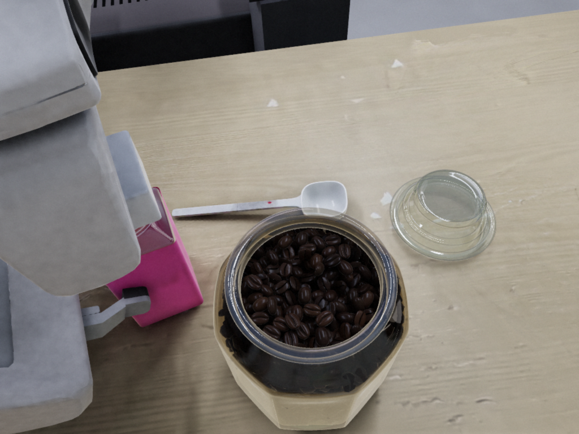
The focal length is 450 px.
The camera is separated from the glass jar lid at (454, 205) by 387 mm.
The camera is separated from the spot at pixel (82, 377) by 266 mm.
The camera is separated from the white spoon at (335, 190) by 439 mm.
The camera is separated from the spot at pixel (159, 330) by 376 mm.
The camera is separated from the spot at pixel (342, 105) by 529 mm.
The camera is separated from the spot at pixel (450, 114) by 514 mm.
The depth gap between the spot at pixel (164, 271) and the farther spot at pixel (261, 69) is 247 mm.
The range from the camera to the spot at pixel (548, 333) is 364 mm.
